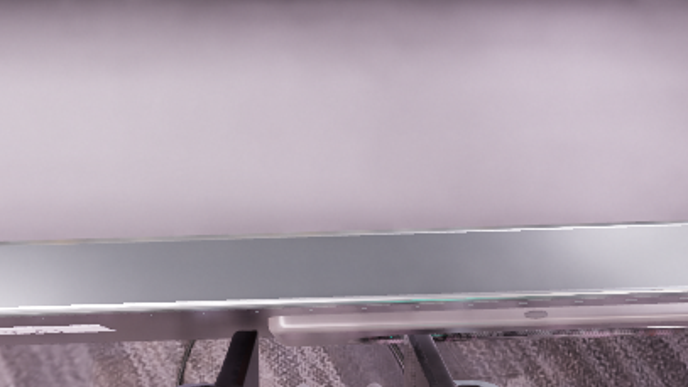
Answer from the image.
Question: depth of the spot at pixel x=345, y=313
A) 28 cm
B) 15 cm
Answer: B

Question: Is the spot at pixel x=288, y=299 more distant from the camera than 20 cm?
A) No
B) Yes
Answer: A

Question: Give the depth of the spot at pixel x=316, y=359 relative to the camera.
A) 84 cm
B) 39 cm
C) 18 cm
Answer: A

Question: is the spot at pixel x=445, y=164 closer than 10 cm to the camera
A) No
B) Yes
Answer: A

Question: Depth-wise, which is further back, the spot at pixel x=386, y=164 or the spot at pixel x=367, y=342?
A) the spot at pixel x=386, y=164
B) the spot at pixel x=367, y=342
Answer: A

